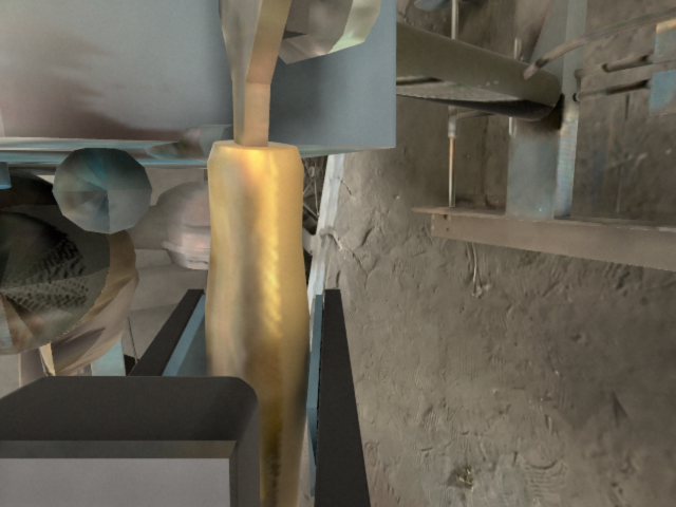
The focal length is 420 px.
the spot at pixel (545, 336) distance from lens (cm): 89.5
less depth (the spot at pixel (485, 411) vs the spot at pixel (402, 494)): spot at pixel (485, 411)
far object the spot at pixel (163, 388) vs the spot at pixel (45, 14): spot at pixel (45, 14)
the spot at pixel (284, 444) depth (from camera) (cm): 10.3
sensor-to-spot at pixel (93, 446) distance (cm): 2.6
